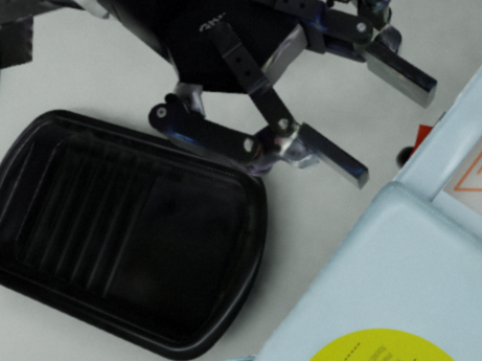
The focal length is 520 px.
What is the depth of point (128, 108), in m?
0.471
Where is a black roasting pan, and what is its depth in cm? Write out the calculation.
Pixel: (123, 264)
Opposite edges: (85, 323), (160, 137)
Apparent size = √((160 − 85)² + (323 − 137)²) = 201 px
Physical size ≈ 15.4 cm
Depth = focal length × physical size ÷ apparent size = 520 × 15.4 ÷ 201 = 39.8 cm
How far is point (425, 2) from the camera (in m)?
0.427
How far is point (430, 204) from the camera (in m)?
0.183
